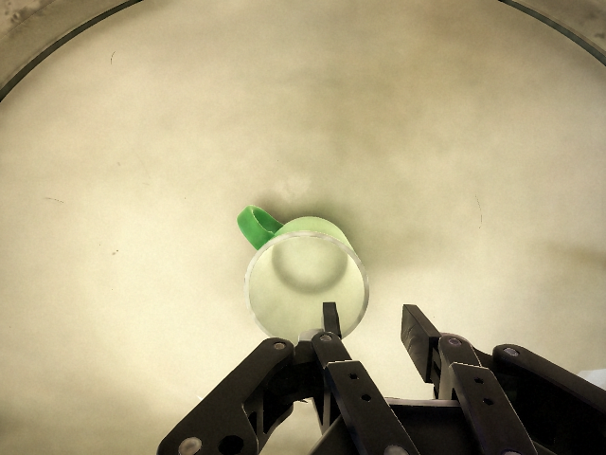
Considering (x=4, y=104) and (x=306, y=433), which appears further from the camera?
(x=306, y=433)

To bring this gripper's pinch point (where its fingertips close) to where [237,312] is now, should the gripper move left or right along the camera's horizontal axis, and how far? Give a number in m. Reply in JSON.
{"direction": "left", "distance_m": 0.098}

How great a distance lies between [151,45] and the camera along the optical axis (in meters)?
0.187

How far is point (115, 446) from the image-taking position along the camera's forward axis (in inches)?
9.29

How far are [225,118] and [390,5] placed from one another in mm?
134

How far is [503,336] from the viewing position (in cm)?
24.2

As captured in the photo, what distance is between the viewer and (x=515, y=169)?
210 mm

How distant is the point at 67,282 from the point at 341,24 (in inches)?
10.77

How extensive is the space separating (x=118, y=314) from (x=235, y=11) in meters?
0.249

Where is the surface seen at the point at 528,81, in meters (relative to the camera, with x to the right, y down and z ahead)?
(0.135, -0.087, 0.178)

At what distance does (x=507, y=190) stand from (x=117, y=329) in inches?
13.09

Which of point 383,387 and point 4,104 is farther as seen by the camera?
point 383,387

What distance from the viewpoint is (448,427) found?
0.079 metres

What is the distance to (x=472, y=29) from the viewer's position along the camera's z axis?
0.171 meters

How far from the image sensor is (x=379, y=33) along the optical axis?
191 mm

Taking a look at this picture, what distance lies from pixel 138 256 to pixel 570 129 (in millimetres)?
323

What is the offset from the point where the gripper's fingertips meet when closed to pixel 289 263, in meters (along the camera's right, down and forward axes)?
(-0.048, -0.019, 0.095)

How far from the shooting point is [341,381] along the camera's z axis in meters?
0.088

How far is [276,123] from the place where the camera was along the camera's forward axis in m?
0.238

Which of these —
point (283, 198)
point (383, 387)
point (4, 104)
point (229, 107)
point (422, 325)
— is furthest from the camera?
point (383, 387)

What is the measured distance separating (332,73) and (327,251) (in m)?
0.139

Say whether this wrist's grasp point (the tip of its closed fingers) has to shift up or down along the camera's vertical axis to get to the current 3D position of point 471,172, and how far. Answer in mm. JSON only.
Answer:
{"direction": "up", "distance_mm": 93}

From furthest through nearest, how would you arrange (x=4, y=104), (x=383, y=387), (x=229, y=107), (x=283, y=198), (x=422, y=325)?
(x=383, y=387) → (x=283, y=198) → (x=229, y=107) → (x=4, y=104) → (x=422, y=325)

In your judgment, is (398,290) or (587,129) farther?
(398,290)

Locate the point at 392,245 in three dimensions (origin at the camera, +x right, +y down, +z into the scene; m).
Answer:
(0.078, 0.016, 0.261)

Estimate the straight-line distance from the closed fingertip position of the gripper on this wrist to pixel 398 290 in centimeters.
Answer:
11.2

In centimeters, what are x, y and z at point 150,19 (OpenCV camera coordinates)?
(-8.9, -12.1, 17.3)
